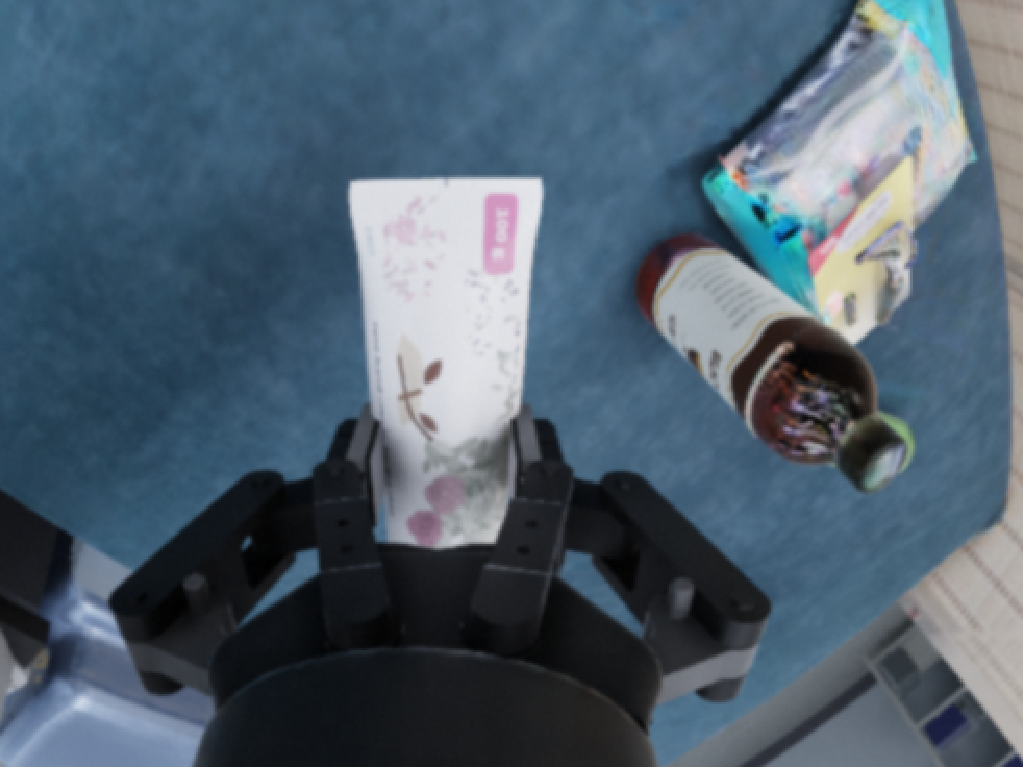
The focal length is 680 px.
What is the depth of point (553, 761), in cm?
6.9
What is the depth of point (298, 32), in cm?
27.8
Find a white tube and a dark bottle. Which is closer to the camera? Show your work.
White tube: at (480, 265), depth ≈ 18.1 cm
Dark bottle: at (767, 376), depth ≈ 28.6 cm
Compare the depths: 18.1 < 28.6
Answer: white tube
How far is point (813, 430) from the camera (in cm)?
27.0
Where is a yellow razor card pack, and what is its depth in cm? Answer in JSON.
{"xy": [874, 276], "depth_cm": 40.5}
